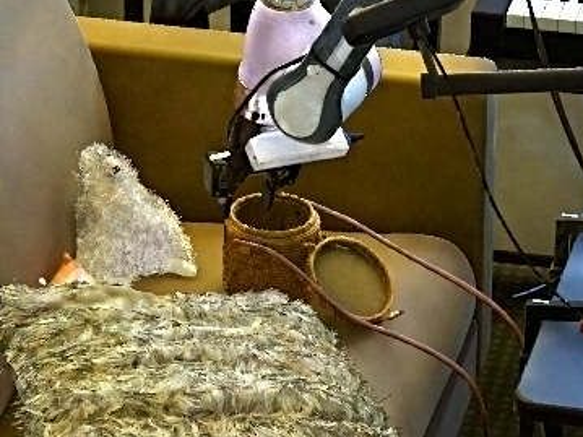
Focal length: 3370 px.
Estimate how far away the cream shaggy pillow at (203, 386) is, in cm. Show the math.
Real span ≈ 43.1 cm
Opposite edges: (16, 386), (366, 386)
Span in pixels = 366 − 16 = 350 px
Depth = focal length × real span ÷ span in pixels = 3370 × 43.1 ÷ 350 = 415.0 cm
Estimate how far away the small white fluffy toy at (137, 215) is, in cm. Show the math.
Real span ≈ 14.1 cm
Opposite edges: (74, 215), (177, 215)
Span in pixels = 177 − 74 = 103 px
Depth = focal length × real span ÷ span in pixels = 3370 × 14.1 ÷ 103 = 461.3 cm
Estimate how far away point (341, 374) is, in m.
4.160
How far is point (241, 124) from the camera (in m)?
4.370
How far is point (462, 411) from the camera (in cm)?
477.5
